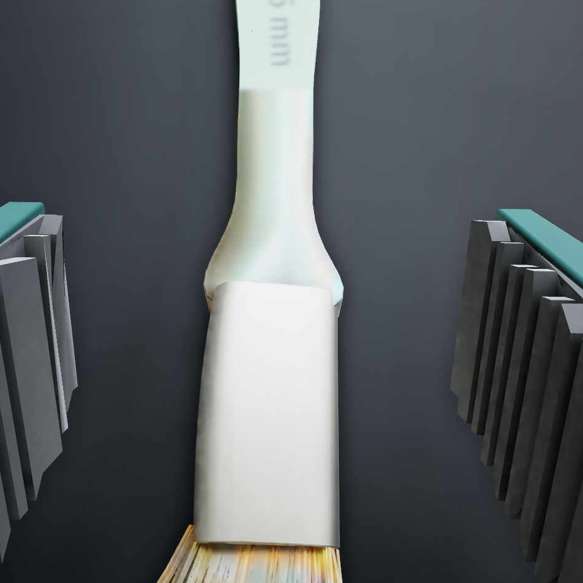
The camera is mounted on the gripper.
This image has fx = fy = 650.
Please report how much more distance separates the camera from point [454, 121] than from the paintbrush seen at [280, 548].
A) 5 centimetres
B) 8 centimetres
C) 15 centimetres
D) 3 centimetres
A)
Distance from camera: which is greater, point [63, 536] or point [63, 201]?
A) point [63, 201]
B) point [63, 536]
A)
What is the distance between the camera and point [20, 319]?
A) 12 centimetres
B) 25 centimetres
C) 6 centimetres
C)
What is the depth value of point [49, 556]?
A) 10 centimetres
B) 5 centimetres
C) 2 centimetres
A)
